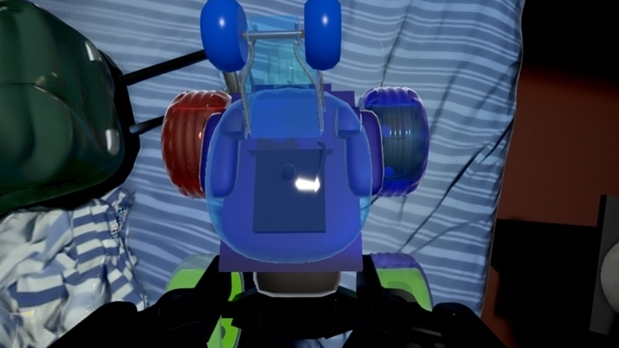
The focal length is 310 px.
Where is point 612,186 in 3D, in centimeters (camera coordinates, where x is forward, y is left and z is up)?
(95.0, -93.3, -4.0)

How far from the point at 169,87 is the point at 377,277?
0.610 metres

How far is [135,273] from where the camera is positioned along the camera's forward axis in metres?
0.575

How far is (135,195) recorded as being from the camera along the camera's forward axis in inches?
23.44

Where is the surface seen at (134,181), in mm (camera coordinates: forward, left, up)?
(600, 337, -14)

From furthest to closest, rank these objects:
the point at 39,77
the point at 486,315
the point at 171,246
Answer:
the point at 486,315
the point at 171,246
the point at 39,77

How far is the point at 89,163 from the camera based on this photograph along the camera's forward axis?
0.488 metres

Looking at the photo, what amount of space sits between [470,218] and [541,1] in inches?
36.87

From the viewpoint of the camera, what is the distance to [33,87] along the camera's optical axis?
43.4 centimetres

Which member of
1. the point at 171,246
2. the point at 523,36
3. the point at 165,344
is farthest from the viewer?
the point at 523,36

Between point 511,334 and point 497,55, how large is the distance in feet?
2.682

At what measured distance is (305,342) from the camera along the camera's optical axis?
53.7cm

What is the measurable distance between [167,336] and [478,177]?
0.594 metres

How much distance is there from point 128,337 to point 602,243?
2.264 ft

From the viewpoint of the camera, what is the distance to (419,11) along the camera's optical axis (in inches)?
23.19

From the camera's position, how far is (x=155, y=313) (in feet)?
0.380

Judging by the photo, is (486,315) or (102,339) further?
(486,315)

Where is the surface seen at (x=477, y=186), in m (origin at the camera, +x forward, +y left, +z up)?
(0.567, -0.307, -0.024)

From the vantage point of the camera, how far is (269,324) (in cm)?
17.6

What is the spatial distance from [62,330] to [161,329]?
0.580 m

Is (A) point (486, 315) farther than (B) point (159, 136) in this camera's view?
Yes

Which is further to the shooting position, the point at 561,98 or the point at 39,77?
the point at 561,98

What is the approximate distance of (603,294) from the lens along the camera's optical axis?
1.672 feet
